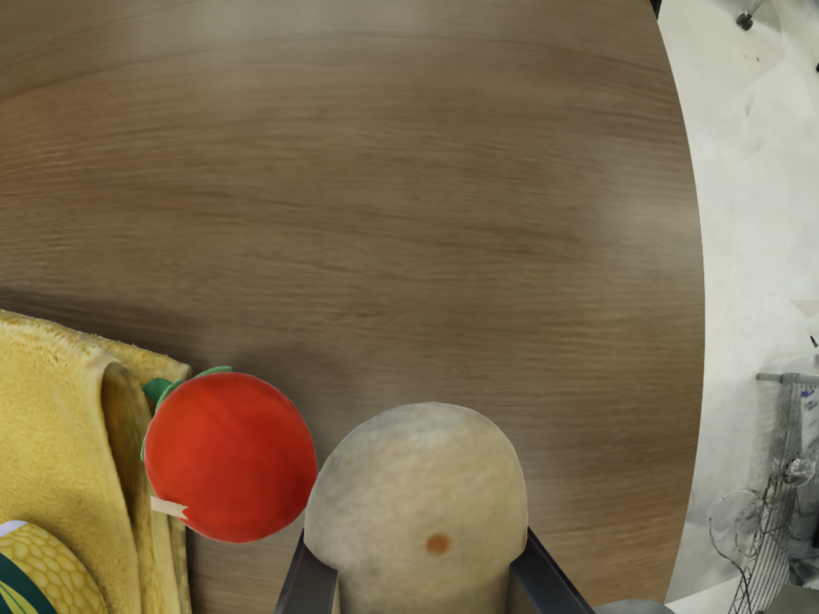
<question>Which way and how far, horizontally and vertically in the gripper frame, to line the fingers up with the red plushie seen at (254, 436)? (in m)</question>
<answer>0.038m left; 0.018m up</answer>
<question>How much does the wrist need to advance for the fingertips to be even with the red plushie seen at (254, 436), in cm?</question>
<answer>3.4cm</answer>
